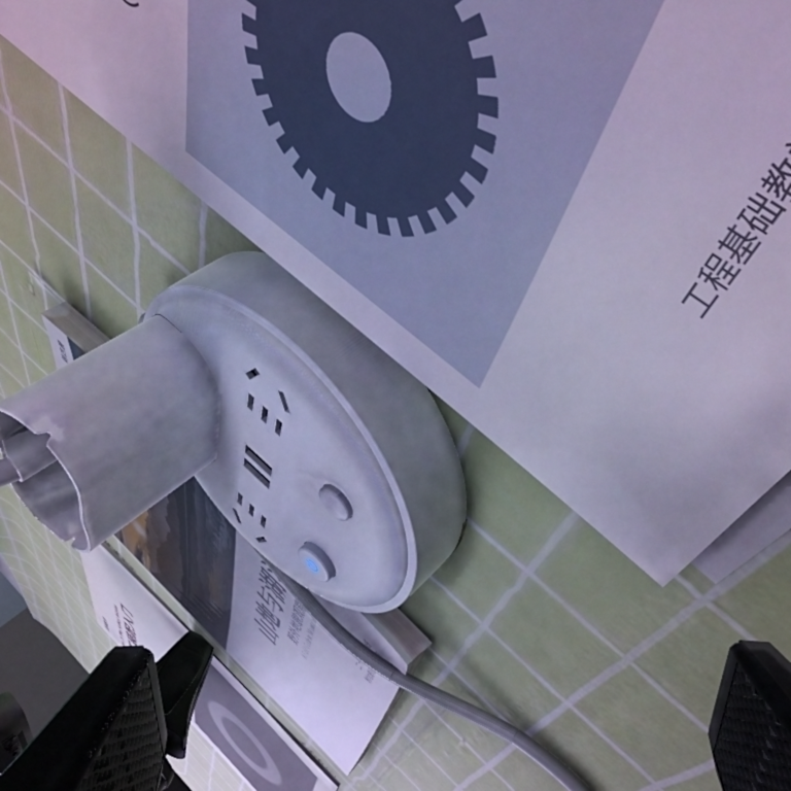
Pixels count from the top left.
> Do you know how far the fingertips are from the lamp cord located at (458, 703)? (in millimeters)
About 213 mm.
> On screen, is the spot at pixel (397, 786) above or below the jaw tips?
The spot at pixel (397, 786) appears below the jaw tips in the picture.
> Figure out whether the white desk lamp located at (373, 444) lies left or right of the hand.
For the white desk lamp located at (373, 444), it's left.
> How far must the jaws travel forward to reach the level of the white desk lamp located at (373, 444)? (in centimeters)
The white desk lamp located at (373, 444): 10.7 cm.
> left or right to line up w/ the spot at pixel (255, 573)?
Should be left.
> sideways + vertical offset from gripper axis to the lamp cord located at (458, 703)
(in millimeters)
The sideways and vertical offset from the gripper's axis to the lamp cord located at (458, 703) is 18 mm to the right and 159 mm down.
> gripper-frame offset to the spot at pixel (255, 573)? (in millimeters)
The hand-frame displacement from the fingertips to the spot at pixel (255, 573) is 74 mm to the left, 157 mm down and 217 mm forward.
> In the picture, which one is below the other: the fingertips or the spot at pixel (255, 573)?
In the picture, the fingertips are below the spot at pixel (255, 573).
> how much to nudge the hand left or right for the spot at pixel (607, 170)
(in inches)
It's 1.1 in to the right.
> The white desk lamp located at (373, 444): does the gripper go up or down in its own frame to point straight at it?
In the end effector's frame, pointing straight at the white desk lamp located at (373, 444) requires the gripper to move down.
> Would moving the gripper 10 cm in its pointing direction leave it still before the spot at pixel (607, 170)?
No
